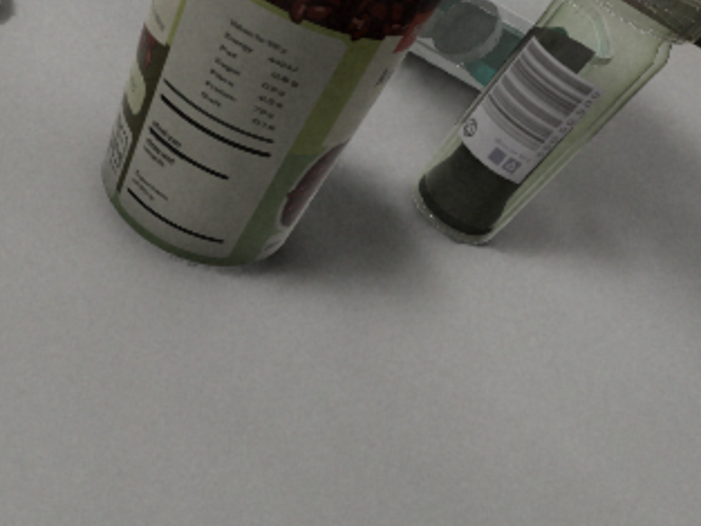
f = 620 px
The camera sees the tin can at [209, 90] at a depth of 153 millimetres.
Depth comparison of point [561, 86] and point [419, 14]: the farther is point [561, 86].
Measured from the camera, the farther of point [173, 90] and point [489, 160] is point [489, 160].
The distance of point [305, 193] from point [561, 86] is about 101 millimetres.
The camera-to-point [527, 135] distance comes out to 243 millimetres.
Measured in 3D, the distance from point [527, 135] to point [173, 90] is 139 millimetres.
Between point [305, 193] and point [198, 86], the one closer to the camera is point [198, 86].
